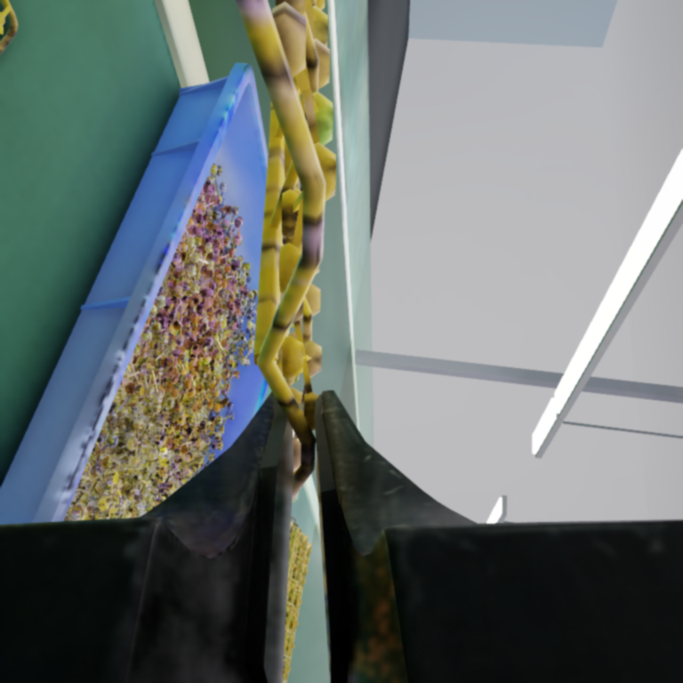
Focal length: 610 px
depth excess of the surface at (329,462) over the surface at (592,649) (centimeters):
6.9
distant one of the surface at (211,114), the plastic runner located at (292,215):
surface at (211,114)
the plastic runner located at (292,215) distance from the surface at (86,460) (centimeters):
25.8
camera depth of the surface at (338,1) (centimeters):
110.9
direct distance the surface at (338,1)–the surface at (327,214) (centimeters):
38.3
